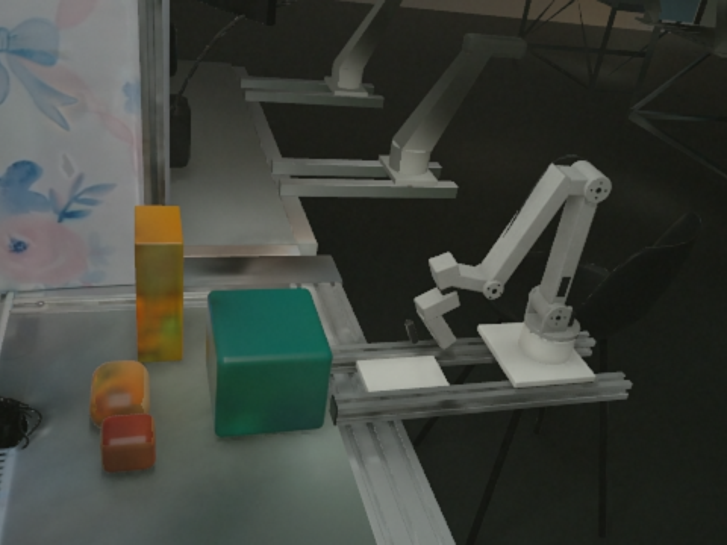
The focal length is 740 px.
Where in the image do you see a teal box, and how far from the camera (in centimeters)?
(265, 394), 89.9 centimeters

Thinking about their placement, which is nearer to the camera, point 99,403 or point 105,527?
point 105,527

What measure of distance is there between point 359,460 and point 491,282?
29.0 cm

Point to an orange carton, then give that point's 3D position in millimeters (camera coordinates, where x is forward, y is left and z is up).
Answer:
(159, 220), at (994, 272, 70)

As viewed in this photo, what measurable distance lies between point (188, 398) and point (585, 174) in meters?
0.595

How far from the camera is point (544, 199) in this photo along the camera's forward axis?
3.075 ft

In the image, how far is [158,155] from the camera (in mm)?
1045

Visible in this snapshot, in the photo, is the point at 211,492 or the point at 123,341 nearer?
the point at 211,492

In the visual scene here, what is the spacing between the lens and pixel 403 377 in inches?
41.00

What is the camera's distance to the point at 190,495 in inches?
33.15

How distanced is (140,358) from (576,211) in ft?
2.046

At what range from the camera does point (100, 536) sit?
2.563 ft

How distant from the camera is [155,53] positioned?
3.198 feet

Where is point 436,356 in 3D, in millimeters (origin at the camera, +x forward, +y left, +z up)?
(1098, -110, -126)

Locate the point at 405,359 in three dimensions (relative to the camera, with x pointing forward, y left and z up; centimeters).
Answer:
(107.8, -6.1, -12.8)

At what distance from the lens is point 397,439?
38.50 inches

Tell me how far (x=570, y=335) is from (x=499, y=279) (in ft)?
0.505

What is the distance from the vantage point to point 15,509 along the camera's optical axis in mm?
798

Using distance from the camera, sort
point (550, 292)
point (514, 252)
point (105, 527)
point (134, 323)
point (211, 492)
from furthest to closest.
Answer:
point (134, 323), point (550, 292), point (514, 252), point (211, 492), point (105, 527)

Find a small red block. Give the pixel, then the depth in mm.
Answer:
(120, 438), 836 mm
